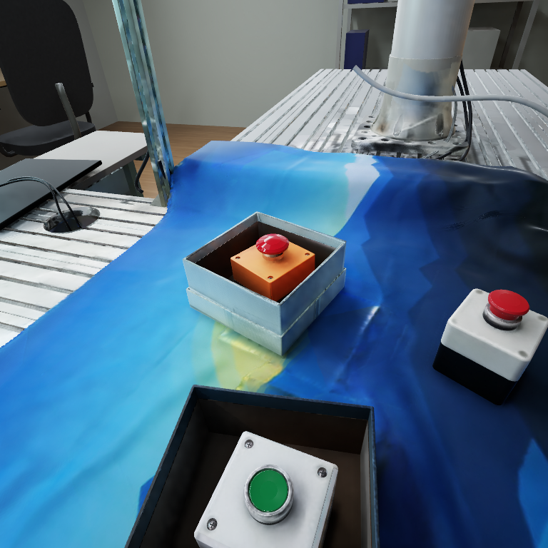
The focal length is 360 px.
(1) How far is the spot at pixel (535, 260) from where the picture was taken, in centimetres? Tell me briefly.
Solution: Estimated at 48.5cm.
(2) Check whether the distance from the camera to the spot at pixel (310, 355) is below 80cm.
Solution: yes
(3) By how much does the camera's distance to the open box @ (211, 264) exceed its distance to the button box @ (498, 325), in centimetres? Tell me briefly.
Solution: The gap is 14.6cm.
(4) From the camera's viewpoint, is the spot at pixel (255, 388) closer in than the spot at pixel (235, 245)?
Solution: yes
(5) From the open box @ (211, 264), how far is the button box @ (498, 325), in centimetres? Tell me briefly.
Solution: My estimate is 32.9cm.
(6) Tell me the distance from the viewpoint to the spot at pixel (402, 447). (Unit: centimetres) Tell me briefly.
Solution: Looks like 31.2cm.
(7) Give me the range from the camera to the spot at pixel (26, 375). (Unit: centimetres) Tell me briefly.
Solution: The camera is 40.1cm from the spot at pixel (26, 375).
